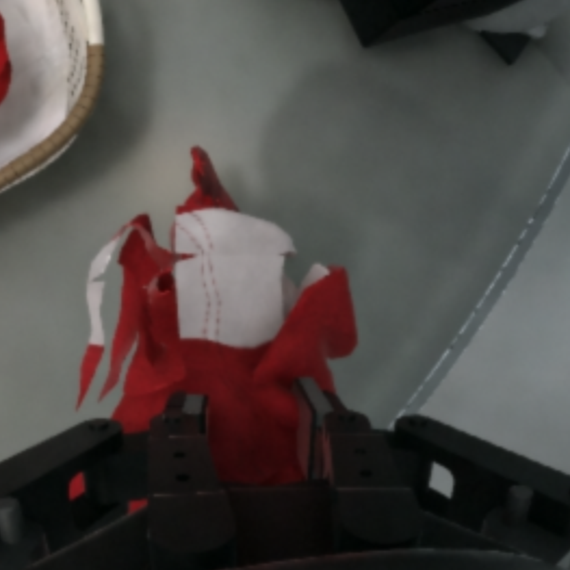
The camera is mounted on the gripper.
Operator: Is the surface at <152, 490> or is the surface at <241, 148> the farther one from the camera? Reply in plain English.
Robot: The surface at <241, 148>, I'd say.
Operator: Estimate how far the surface at <241, 148> lies from the surface at <152, 490> in the physical scene. Reply in plain English.
Robot: It comes to 352 mm.
Operator: Please identify which of the surface at <261, 454> and the surface at <380, 315> is nearest the camera. Reply in plain English.
Robot: That's the surface at <261, 454>.
Operator: how about the surface at <423, 389>, is it farther than 200 mm from the camera
Robot: yes
Operator: I need to know: is the surface at <306, 232> nearer the camera than the surface at <172, 488> is?
Robot: no
Operator: How distant is the surface at <423, 389> from the surface at <306, 232>? Reply in plain English.
Robot: Roughly 173 mm in a straight line.
